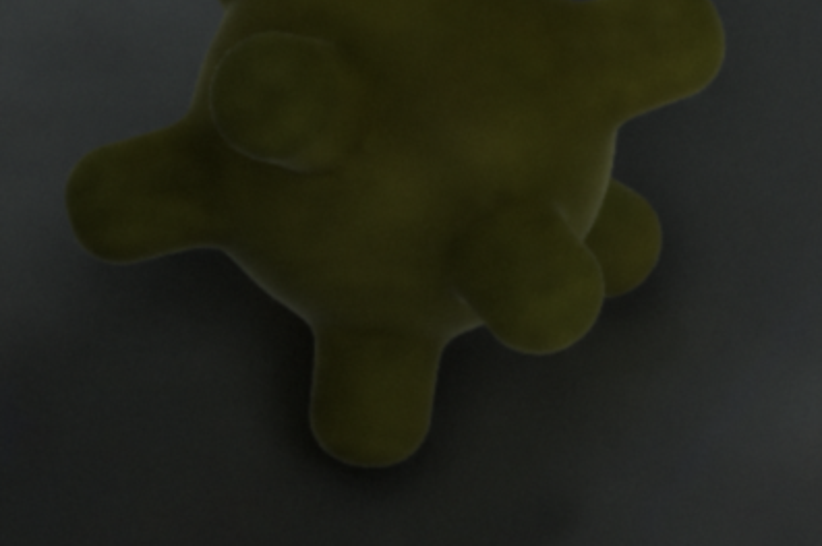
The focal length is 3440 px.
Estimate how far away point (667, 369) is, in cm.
42.1
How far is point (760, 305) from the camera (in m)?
0.429
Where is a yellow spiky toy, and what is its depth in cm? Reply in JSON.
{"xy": [483, 131], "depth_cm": 38.6}
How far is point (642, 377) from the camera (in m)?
0.420
